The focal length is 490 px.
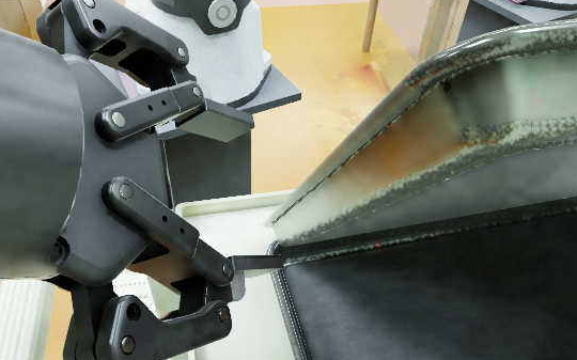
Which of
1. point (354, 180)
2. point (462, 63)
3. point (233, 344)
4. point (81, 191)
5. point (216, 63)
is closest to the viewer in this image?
point (462, 63)

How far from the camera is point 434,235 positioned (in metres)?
0.534

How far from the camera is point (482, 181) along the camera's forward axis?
213mm

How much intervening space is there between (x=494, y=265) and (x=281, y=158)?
150.8 cm

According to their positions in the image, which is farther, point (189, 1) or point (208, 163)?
point (208, 163)

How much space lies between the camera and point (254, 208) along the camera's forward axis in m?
0.555

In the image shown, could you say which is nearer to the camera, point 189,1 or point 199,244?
point 199,244

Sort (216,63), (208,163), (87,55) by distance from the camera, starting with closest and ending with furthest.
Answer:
(87,55), (216,63), (208,163)

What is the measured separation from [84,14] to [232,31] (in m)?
0.400

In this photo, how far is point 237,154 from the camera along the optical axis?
2.407 ft

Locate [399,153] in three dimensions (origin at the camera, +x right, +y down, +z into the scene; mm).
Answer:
(40, -10, 181)

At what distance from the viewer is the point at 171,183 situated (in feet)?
2.300

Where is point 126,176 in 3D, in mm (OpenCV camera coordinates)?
(-58, -1, 173)

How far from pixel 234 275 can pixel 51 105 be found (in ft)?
0.357

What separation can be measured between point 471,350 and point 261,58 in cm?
42.2

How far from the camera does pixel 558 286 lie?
0.492 m

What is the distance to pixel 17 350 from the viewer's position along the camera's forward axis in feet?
0.994

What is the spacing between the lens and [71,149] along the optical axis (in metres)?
0.128

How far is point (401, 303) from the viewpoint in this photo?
0.469 meters

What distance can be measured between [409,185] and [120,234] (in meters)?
0.107

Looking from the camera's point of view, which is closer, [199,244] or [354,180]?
[199,244]

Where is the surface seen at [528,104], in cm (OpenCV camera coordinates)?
(6.4, -2.0, 13.4)

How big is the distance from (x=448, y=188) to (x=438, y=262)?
0.314m
